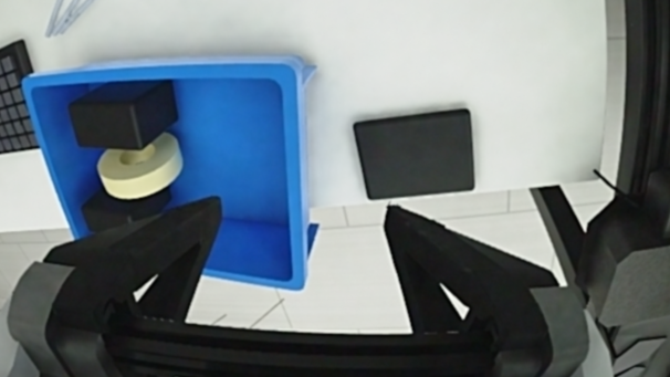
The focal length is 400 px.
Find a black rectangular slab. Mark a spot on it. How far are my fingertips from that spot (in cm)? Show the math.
Where the fingertips would meet: at (303, 207), depth ≈ 16.0 cm
Black rectangular slab: at (404, 155), depth ≈ 29.8 cm
Ahead = object depth - fingertip depth = 29.8 - 16.0 = 13.8 cm
Right of the fingertips ≈ 7.8 cm
Down from the fingertips ≈ -3.4 cm
Distance = √(ahead² + right² + down²) = √(13.8² + 7.8² + (-3.4)²) = 16.2 cm
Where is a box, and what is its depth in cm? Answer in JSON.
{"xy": [96, 114], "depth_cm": 27.6}
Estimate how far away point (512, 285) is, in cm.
8.5
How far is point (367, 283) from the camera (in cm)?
136.9
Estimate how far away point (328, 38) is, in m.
0.27
